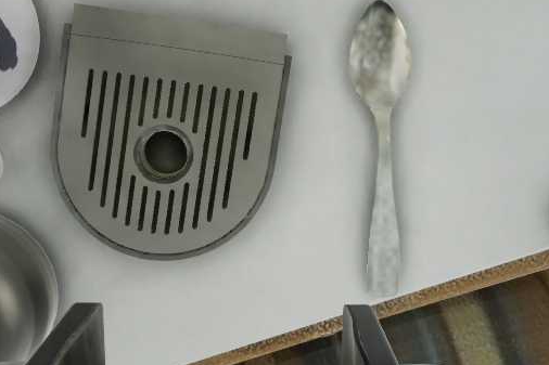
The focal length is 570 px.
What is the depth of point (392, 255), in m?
0.300
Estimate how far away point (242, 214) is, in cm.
27.5
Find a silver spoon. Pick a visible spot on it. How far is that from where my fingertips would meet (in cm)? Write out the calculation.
Where the fingertips would meet: at (224, 334), depth ≈ 14.7 cm
Silver spoon: at (387, 57), depth ≈ 29.0 cm
Ahead = object depth - fingertip depth = 29.0 - 14.7 = 14.3 cm
Right of the fingertips ≈ 7.5 cm
Down from the fingertips ≈ -9.7 cm
Straight-line distance = √(ahead² + right² + down²) = √(14.3² + 7.5² + (-9.7)²) = 18.8 cm
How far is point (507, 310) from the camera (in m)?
0.373
